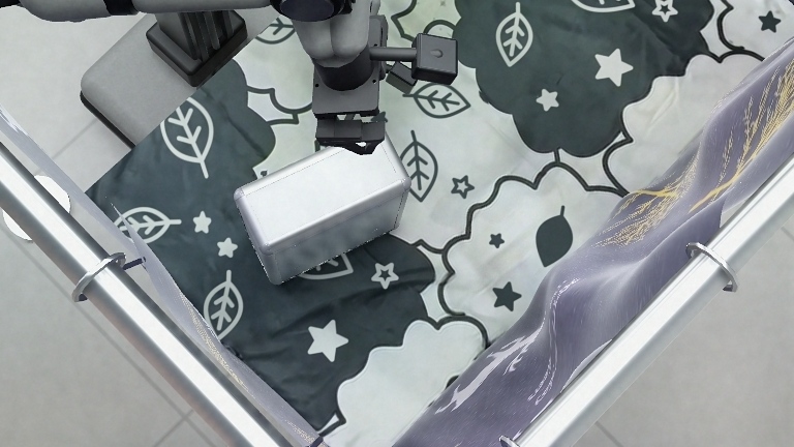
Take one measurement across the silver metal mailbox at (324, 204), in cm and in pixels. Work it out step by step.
Physical size ≈ 21.7 cm
Endpoints: (250, 240), (404, 166)
Size in the image = √((404 − 250)² + (240 − 166)²) = 171 px
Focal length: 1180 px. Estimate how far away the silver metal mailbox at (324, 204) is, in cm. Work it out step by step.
Distance = focal length × physical size / size in the image = 1180 × 21.7 / 171 = 149.7 cm
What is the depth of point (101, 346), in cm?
246.1
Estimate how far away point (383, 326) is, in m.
1.758
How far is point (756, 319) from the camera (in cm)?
254.7
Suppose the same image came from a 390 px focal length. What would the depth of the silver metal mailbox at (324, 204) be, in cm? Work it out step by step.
Distance = focal length × physical size / size in the image = 390 × 21.7 / 171 = 49.5 cm
